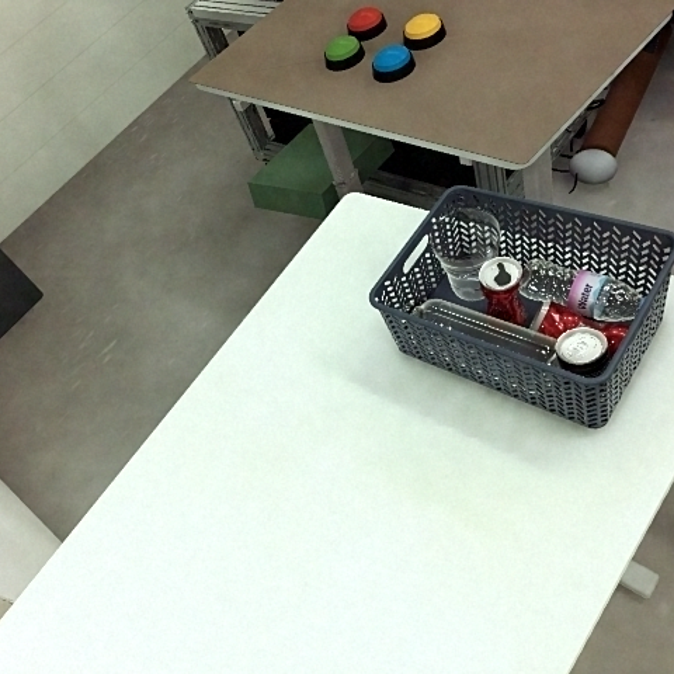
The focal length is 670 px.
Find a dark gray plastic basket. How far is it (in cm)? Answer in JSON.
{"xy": [548, 403], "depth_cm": 78.7}
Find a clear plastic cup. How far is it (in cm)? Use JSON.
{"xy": [475, 229], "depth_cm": 91.3}
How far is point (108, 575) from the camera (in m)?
0.87
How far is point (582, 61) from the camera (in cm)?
117.3
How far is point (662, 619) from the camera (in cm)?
138.7
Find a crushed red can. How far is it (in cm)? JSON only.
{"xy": [503, 301], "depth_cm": 82.8}
